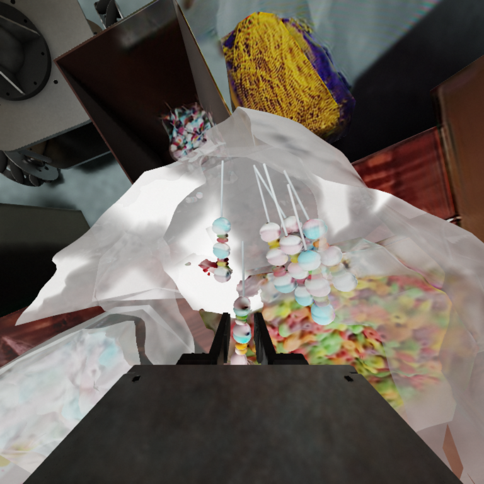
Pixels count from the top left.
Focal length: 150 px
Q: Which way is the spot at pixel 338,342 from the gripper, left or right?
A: right
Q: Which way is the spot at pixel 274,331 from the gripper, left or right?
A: right
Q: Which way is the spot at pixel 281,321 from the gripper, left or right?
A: right
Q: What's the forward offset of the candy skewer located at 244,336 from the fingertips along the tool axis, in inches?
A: 1 in
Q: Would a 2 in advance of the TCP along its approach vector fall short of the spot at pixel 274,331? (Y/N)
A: N
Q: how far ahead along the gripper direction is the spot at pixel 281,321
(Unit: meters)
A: 0.03 m
